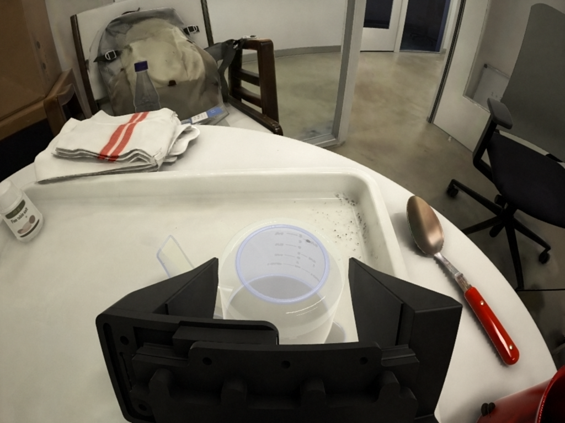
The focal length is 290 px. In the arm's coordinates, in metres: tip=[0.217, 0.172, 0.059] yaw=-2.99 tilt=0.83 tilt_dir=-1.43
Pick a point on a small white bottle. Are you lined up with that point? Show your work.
Small white bottle: at (11, 205)
Where the gripper would land, going straight down: (282, 314)
Offset right in the image ≈ -0.296 m
Offset up in the image ≈ 0.065 m
Image right, in the arm's axes = (cos(yaw), sin(yaw)) = (cos(-2.99), sin(-2.99)) = (-0.989, -0.151)
Image up, in the arm's axes = (-sin(yaw), cos(yaw)) = (0.151, -0.989)
Move = offset right × image right + offset up × image up = -0.296 × (-0.989, -0.151) + 0.065 × (0.151, -0.989) = (0.303, -0.020) m
Goal = tip + move = (0.217, 0.172) + (0.303, -0.020) = (0.520, 0.152) m
Length of the move = √(0.303² + (-0.020)²) = 0.304 m
Lined up (within 0.02 m)? 0.304 ≥ 0.02, so no
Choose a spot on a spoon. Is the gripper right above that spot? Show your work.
Spoon: at (426, 226)
Where the gripper would land, going straight down: (282, 314)
Offset right in the image ≈ 0.144 m
Offset up in the image ≈ 0.084 m
Image right, in the arm's axes = (cos(yaw), sin(yaw)) = (cos(-2.99), sin(-2.99)) = (-0.989, -0.151)
Image up, in the arm's axes = (-sin(yaw), cos(yaw)) = (0.151, -0.989)
Move = offset right × image right + offset up × image up = 0.144 × (-0.989, -0.151) + 0.084 × (0.151, -0.989) = (-0.130, -0.105) m
Goal = tip + move = (0.217, 0.172) + (-0.130, -0.105) = (0.087, 0.067) m
Length of the move = √((-0.130)² + (-0.105)²) = 0.167 m
Lined up (within 0.02 m)? 0.167 ≥ 0.02, so no
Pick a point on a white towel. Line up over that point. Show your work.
White towel: at (86, 147)
Where the gripper would land, going straight down: (282, 314)
Offset right in the image ≈ -0.226 m
Offset up in the image ≈ 0.153 m
Image right, in the arm's axes = (cos(yaw), sin(yaw)) = (cos(-2.99), sin(-2.99)) = (-0.989, -0.151)
Image up, in the arm's axes = (-sin(yaw), cos(yaw)) = (0.151, -0.989)
Move = offset right × image right + offset up × image up = -0.226 × (-0.989, -0.151) + 0.153 × (0.151, -0.989) = (0.247, -0.117) m
Goal = tip + move = (0.217, 0.172) + (0.247, -0.117) = (0.464, 0.055) m
Length of the move = √(0.247² + (-0.117)²) = 0.273 m
Lined up before the move (within 0.02 m)? 0.273 ≥ 0.02, so no
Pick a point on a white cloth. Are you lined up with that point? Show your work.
White cloth: at (181, 136)
Where the gripper would land, going straight down: (282, 314)
Offset right in the image ≈ -0.139 m
Offset up in the image ≈ 0.239 m
Image right, in the arm's axes = (cos(yaw), sin(yaw)) = (cos(-2.99), sin(-2.99)) = (-0.989, -0.151)
Image up, in the arm's axes = (-sin(yaw), cos(yaw)) = (0.151, -0.989)
Move = offset right × image right + offset up × image up = -0.139 × (-0.989, -0.151) + 0.239 × (0.151, -0.989) = (0.174, -0.215) m
Goal = tip + move = (0.217, 0.172) + (0.174, -0.215) = (0.391, -0.043) m
Length of the move = √(0.174² + (-0.215)²) = 0.277 m
Lined up (within 0.02 m)? 0.277 ≥ 0.02, so no
